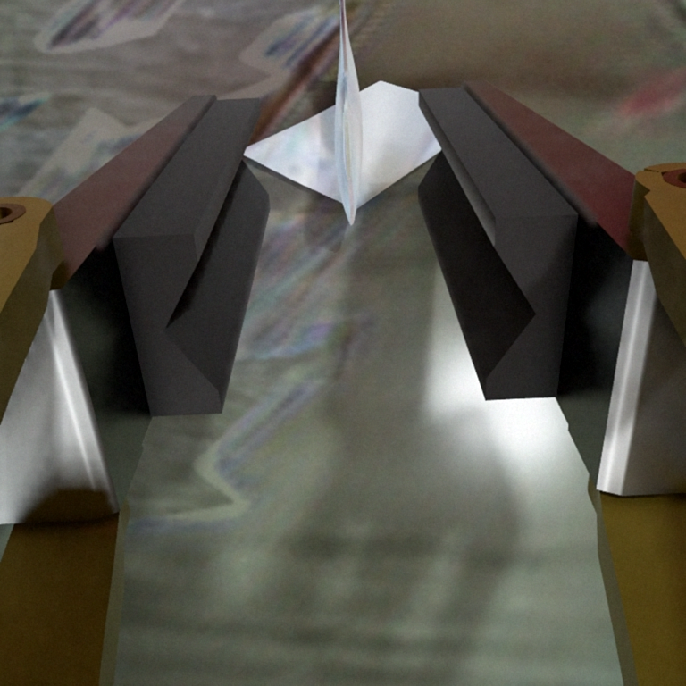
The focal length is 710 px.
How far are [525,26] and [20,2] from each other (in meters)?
0.122

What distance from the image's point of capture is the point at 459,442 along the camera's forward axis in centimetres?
15.1

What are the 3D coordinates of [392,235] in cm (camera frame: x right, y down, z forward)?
(1.1, -2.4, 15.9)

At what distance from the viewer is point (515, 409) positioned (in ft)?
0.497

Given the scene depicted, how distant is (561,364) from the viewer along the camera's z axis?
7.2 cm

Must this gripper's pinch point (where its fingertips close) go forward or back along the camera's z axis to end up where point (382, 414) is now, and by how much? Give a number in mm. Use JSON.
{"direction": "forward", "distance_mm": 24}

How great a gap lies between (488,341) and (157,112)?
0.393 feet

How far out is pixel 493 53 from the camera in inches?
6.58

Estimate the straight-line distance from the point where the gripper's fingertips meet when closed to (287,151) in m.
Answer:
0.036

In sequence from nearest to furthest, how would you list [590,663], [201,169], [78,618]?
[78,618] → [201,169] → [590,663]

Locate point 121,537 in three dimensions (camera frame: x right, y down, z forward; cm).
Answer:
(-2.0, 1.8, 6.5)

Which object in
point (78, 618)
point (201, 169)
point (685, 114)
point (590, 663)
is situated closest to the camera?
point (78, 618)

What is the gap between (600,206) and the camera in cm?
6.4

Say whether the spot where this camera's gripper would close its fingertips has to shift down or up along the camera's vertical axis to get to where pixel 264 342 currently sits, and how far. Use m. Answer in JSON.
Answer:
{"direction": "down", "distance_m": 0.034}

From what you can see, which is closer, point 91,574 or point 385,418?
point 91,574

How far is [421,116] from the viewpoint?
0.162 metres

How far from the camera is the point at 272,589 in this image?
146 mm

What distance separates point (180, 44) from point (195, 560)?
118 millimetres

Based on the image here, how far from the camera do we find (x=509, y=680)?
0.142 m

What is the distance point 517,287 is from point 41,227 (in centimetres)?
4.7

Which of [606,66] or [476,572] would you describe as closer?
[476,572]

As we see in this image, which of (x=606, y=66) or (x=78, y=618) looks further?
(x=606, y=66)

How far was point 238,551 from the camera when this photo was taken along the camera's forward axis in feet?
0.483

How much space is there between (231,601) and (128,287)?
0.097 metres

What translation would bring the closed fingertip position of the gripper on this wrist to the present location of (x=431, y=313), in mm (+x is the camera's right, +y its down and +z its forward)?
(20, 28, 28)

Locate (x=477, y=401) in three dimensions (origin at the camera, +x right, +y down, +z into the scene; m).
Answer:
(0.029, 0.012, 0.152)

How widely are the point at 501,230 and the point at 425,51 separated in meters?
0.118
